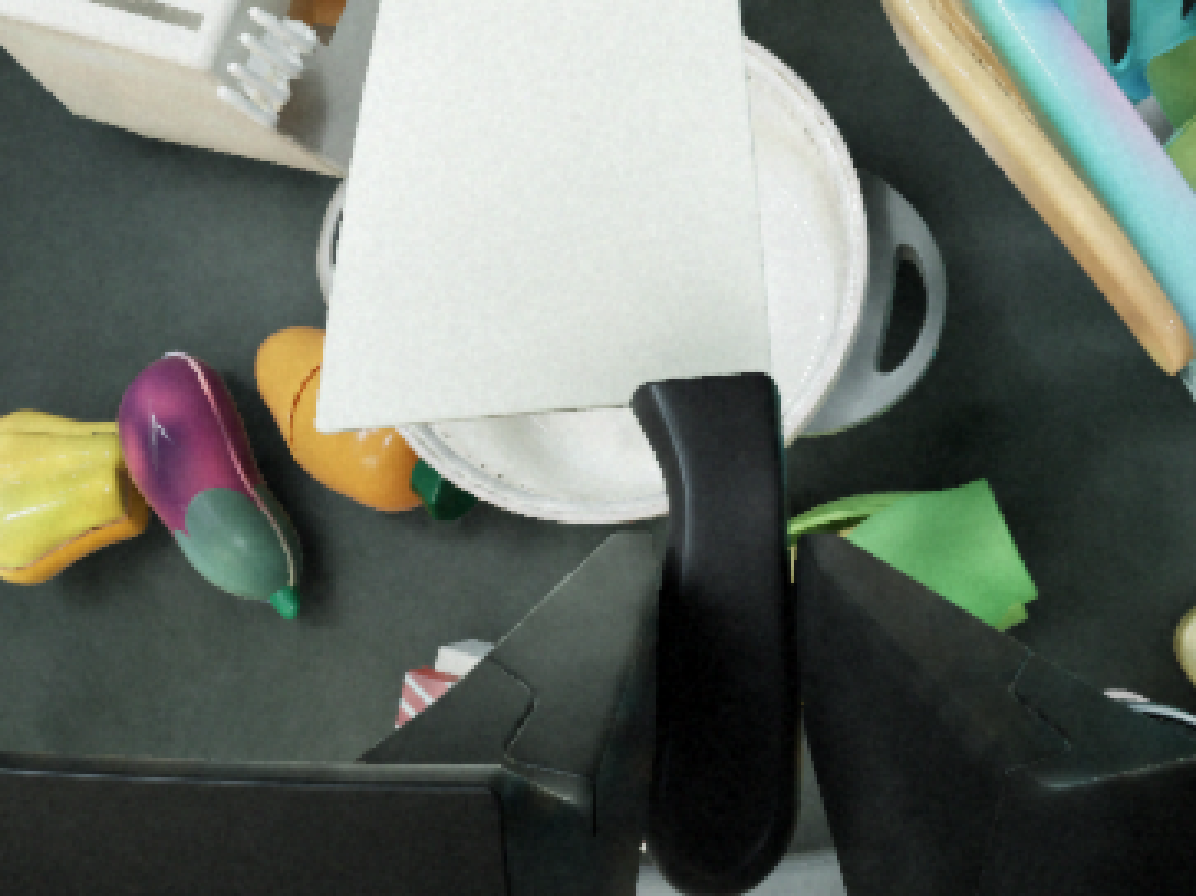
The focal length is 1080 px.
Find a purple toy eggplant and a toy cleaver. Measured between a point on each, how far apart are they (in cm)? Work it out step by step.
Purple toy eggplant: pixel (166, 413), depth ~ 28.2 cm
Toy cleaver: pixel (551, 107), depth ~ 11.5 cm
Gap across the image ~ 11.7 cm
Depth gap = 28.2 - 11.5 = 16.7 cm
Total distance = sqrt(gap across the image**2 + depth gap**2) = sqrt(11.7**2 + 16.7**2) = 20.4 cm
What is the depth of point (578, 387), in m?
0.11
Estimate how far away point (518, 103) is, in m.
0.12
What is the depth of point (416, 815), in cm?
3.7
